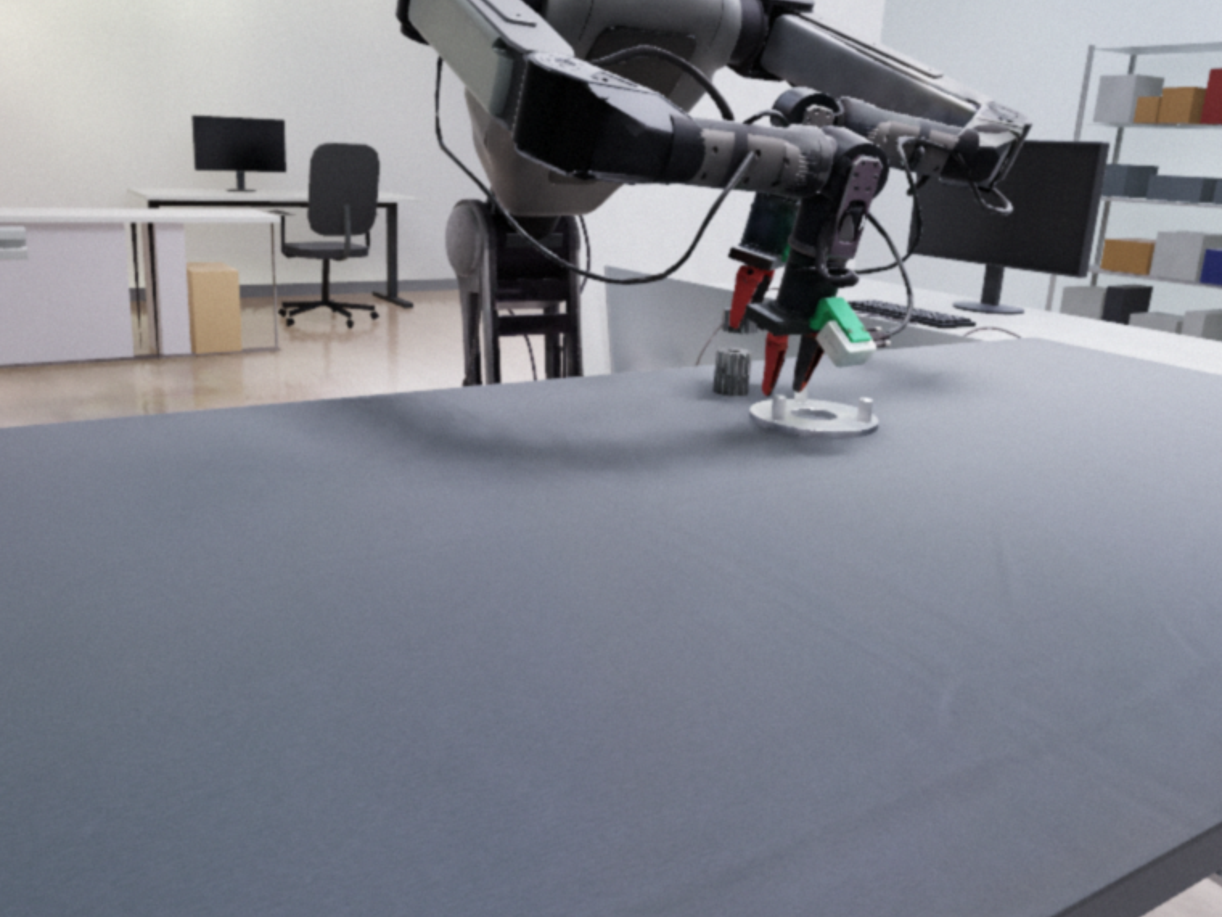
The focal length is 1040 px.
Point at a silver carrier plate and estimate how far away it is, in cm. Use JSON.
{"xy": [838, 425], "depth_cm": 108.7}
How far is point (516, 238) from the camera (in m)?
1.537
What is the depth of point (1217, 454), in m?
1.075
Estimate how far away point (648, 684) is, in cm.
56.3
